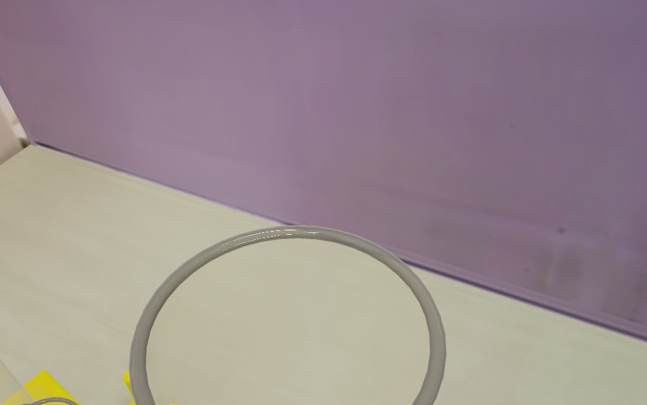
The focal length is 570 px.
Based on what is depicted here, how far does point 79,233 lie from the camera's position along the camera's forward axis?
48.5cm

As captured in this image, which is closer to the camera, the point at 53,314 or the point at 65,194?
the point at 53,314

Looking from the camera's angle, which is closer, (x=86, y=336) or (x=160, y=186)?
(x=86, y=336)

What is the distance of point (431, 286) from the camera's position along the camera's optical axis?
41.7 cm

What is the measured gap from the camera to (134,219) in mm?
493

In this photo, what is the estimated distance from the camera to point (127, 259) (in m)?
0.458

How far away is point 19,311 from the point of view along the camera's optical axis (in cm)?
42.4

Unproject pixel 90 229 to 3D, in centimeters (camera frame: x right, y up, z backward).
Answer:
(-20.1, -2.3, -48.8)

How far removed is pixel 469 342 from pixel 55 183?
404 mm

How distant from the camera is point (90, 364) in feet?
1.261

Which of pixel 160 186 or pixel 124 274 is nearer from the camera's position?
pixel 124 274

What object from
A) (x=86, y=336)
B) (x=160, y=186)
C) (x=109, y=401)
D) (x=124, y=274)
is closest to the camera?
(x=109, y=401)

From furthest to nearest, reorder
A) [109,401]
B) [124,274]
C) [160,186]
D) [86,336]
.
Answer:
[160,186], [124,274], [86,336], [109,401]

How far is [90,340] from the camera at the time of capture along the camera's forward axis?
400 mm

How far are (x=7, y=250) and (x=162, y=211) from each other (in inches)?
5.10

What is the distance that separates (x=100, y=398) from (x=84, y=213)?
19.4cm

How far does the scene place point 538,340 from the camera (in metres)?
0.377

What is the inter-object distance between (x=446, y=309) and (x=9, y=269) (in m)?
0.346

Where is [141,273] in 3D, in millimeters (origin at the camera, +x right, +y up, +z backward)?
(-143, -55, -445)

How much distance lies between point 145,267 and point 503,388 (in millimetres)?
278

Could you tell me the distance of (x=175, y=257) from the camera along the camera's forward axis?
1.496 feet

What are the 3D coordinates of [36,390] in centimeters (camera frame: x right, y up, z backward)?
(-13.6, -8.9, -26.9)

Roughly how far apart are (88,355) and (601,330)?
34.9 centimetres
